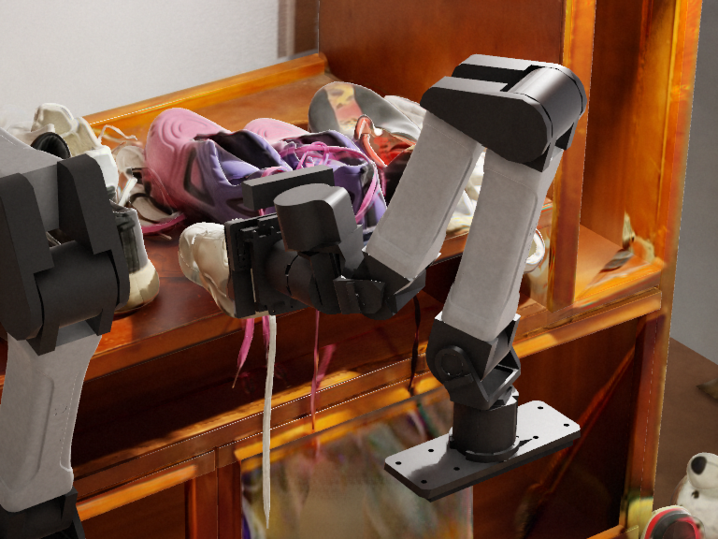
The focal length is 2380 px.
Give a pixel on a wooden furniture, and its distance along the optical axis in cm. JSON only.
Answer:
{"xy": [203, 499], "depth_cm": 265.9}

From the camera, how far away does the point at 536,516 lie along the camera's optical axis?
325.3 centimetres

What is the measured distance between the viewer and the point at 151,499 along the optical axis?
3.269m

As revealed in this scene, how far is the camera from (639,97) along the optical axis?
2.935m

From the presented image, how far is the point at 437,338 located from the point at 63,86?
92.3 centimetres

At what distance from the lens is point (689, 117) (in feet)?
9.527

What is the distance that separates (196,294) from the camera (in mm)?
2606

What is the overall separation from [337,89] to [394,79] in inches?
4.80

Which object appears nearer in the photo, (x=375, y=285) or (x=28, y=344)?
(x=28, y=344)

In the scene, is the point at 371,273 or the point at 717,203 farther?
the point at 717,203

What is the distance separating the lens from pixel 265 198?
7.708 feet

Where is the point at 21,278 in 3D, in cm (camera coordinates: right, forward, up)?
(-25.5, 180.5, -0.7)

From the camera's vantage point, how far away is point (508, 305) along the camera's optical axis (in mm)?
2241

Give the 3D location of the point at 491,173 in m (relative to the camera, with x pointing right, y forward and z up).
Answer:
(0.120, 2.165, 0.087)

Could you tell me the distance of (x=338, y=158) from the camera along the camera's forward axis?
2.736 meters

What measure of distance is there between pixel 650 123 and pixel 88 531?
934 millimetres

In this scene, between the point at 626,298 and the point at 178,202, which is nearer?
the point at 178,202

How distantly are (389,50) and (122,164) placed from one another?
0.409m
